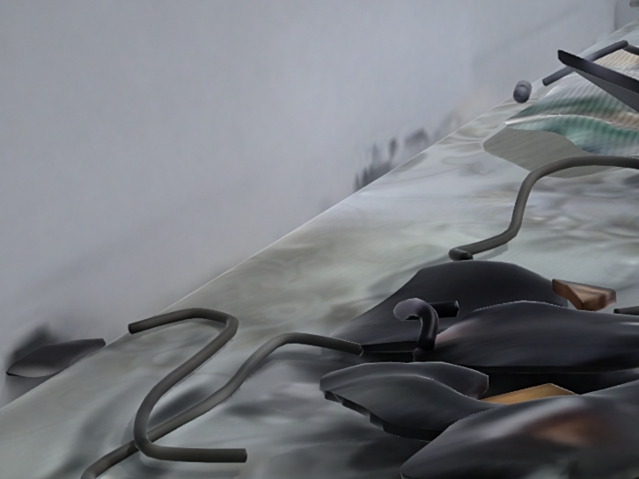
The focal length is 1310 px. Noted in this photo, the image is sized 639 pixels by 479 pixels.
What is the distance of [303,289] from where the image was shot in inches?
21.94

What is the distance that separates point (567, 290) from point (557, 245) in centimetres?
10.9

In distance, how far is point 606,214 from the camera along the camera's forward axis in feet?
1.98

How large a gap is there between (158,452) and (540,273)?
0.649ft

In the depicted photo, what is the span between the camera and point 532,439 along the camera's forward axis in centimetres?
33.8

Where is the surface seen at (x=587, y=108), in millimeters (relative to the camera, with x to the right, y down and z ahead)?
(140, -68, 678)

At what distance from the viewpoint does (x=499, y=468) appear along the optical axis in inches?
12.92

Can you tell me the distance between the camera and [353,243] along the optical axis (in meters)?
0.61

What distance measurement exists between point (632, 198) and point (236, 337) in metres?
0.22

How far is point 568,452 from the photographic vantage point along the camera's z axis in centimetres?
33.1

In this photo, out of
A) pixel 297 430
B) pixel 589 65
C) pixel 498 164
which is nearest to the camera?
pixel 297 430

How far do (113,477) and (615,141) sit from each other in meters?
0.32

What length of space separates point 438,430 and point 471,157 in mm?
382

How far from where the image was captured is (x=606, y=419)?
1.137 ft

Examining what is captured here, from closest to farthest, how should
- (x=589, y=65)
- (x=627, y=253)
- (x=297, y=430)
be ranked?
(x=297, y=430)
(x=627, y=253)
(x=589, y=65)

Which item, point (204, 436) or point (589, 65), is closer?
point (204, 436)

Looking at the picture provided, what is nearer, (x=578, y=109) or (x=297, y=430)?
(x=297, y=430)

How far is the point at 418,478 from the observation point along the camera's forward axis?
333mm

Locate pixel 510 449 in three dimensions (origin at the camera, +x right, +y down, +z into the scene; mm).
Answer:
(49, 54, 334)

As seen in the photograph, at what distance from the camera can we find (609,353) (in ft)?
1.34

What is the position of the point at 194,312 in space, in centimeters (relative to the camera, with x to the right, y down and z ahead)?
(-5.1, 3.0, 53.7)

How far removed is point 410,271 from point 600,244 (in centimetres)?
8.4

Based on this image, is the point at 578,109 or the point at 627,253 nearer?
the point at 627,253
